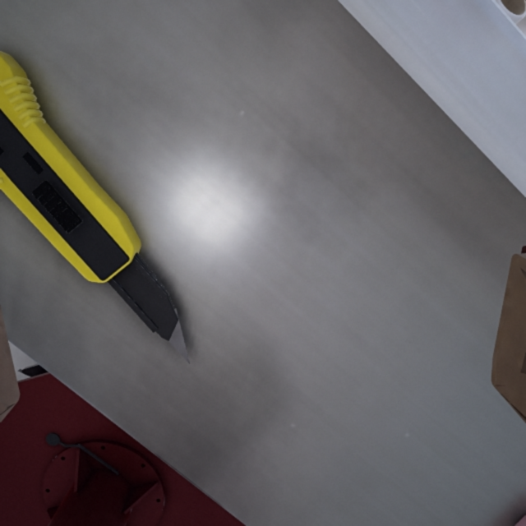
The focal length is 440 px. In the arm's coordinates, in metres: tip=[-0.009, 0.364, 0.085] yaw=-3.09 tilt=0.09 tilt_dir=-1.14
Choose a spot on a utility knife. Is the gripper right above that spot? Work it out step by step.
Utility knife: pixel (94, 234)
Going straight down, the gripper lands at: (266, 204)
Offset right in the image ≈ -0.087 m
Offset up in the image ≈ -0.011 m
Image right, in the arm's axes = (cos(yaw), sin(yaw)) = (cos(-3.09), sin(-3.09)) = (-0.999, -0.052)
Image up, in the arm's axes = (-sin(yaw), cos(yaw)) = (0.052, -0.999)
Move = offset right * image right + offset up * image up = -0.087 * (-0.999, -0.052) + (-0.011) * (0.052, -0.999) = (0.086, 0.016) m
New position = tip + move = (-0.009, 0.364) + (0.086, 0.016) = (0.077, 0.380) m
Distance to move = sqrt(0.086^2 + 0.016^2) = 0.087 m
Lined up (within 0.02 m)? 0.087 >= 0.02, so no
